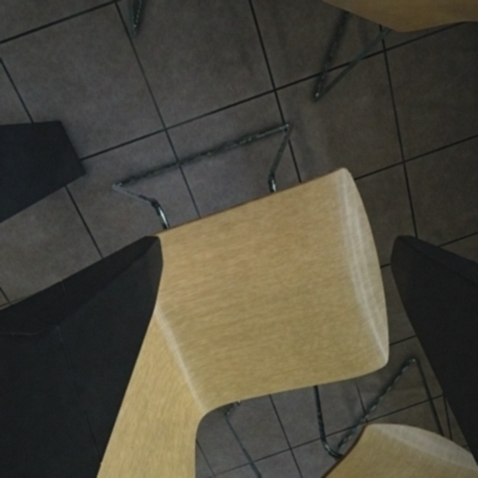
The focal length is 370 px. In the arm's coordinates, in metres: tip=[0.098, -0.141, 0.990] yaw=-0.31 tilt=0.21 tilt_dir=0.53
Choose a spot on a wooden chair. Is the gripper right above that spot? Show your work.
Wooden chair: at (421, 18)
Where the gripper would land: (204, 127)
Gap right in the image ≈ 0.235 m
Gap up in the image ≈ 0.134 m
Image right, in the arm's axes = (cos(yaw), sin(yaw)) = (cos(-0.31), sin(-0.31)) = (0.952, -0.305)
Image up, in the arm's axes = (-sin(yaw), cos(yaw)) = (0.305, 0.952)
Move = gap right × image right + gap up × image up = 0.235 × (0.952, -0.305) + 0.134 × (0.305, 0.952) = (0.265, 0.056) m
Goal = tip + move = (0.098, -0.141) + (0.265, 0.056) = (0.363, -0.085) m
Distance to move = √(0.265² + 0.056²) = 0.271 m
Lined up (within 0.02 m)? 0.271 ≥ 0.02, so no
